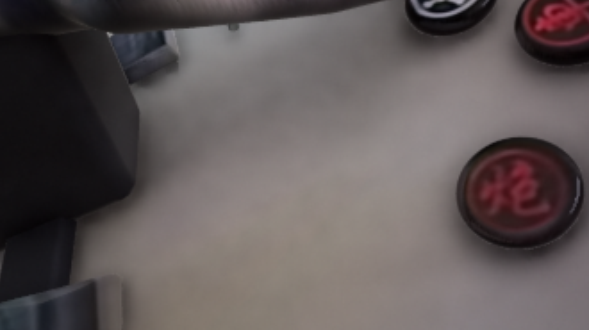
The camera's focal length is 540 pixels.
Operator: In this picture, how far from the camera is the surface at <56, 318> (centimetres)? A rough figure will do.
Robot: 24
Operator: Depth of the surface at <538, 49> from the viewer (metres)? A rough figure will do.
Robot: 0.22
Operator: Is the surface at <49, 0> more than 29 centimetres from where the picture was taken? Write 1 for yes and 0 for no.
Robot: 0
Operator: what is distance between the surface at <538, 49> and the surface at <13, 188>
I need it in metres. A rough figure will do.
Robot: 0.26
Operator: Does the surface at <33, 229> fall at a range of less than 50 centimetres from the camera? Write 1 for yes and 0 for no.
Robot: 1
